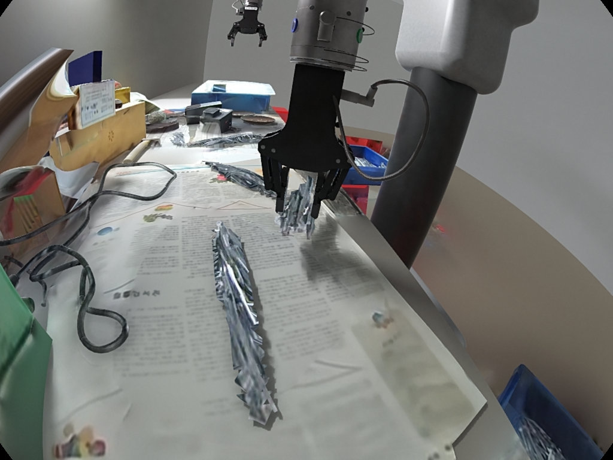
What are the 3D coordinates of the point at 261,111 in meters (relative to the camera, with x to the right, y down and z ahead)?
(-0.177, -0.471, 0.937)

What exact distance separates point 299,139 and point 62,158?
371 mm

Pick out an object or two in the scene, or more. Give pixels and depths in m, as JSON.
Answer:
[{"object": "grey strips", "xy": [522, 423], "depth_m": 0.212}, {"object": "black power cord", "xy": [88, 297], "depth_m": 0.154}]

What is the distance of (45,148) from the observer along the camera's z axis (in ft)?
0.64

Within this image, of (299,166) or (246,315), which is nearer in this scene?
(246,315)

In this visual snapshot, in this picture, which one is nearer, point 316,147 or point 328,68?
point 328,68

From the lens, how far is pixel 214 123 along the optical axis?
2.042ft

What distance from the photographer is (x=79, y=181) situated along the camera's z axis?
27.9 centimetres

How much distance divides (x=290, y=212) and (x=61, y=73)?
375 millimetres

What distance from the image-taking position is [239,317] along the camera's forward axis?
0.582ft

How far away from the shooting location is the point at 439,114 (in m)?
0.35

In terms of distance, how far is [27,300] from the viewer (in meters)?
0.11

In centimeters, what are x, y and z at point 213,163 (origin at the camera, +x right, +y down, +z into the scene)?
(-16.4, -11.6, 42.2)

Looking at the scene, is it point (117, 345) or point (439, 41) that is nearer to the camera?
point (117, 345)

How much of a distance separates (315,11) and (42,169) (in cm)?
35.0

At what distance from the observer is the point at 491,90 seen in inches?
12.10

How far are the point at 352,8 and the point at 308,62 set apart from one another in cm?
5.9

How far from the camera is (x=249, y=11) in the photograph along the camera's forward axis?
0.55 m
